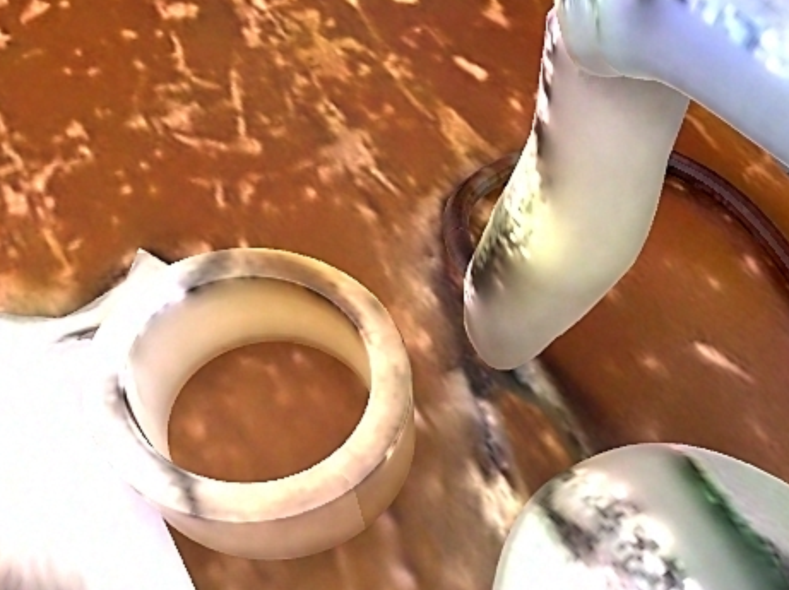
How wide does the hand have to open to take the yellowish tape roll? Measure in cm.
The width of the yellowish tape roll is 8.4 cm.
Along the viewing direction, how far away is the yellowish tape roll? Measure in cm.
The z-distance from the camera to the yellowish tape roll is 27.4 cm.
